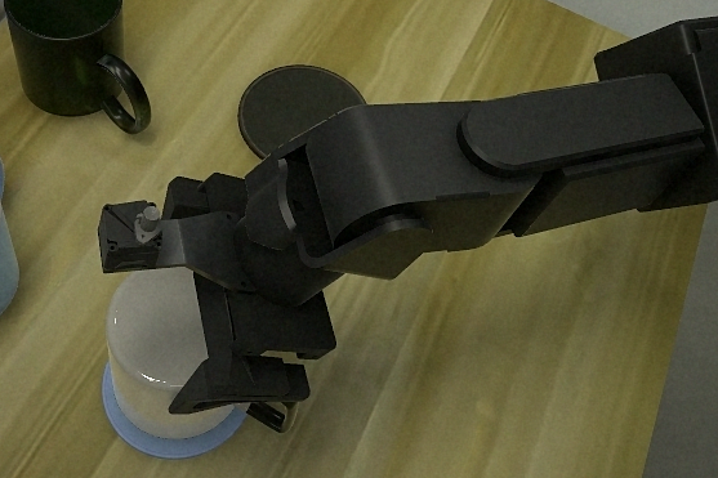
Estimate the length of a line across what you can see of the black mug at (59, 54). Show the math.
True span ≈ 8.1 cm
Edges: (16, 66), (125, 38)
Span in the image = sqrt((125 - 16)^2 + (66 - 38)^2) = 113 px
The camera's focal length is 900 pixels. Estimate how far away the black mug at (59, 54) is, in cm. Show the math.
Depth = focal length * true span / span in the image = 900 * 8.1 / 113 = 64.5 cm
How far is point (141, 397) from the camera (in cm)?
51.4
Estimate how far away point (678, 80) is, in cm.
51.4
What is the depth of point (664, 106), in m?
0.494
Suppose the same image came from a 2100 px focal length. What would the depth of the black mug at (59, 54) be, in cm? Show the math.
Depth = focal length * true span / span in the image = 2100 * 8.1 / 113 = 150.5 cm
